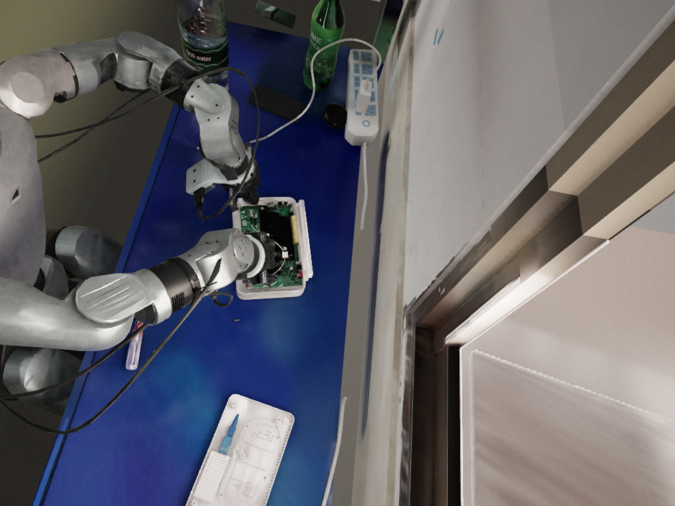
(1) Which of the clear screwdriver seen at (x=132, y=366) or the white charger plug seen at (x=367, y=84) is the shorter distance from the camera?
Solution: clear screwdriver
(2) Let me know the depth of pixel (x=245, y=164). Measure in cm.
Solution: 81.7
(3) How far away from the viewer does the white plastic cover seen at (x=235, y=482) sit in cm?
Solution: 74.3
(4) I'm wondering how far the clear screwdriver seen at (x=132, y=366) is from the white plastic cover seen at (x=235, y=482). Measure in cm.
Solution: 23.1
(5) Tell me if pixel (x=327, y=57) is beyond 200cm from the camera. True or false?
Solution: False.
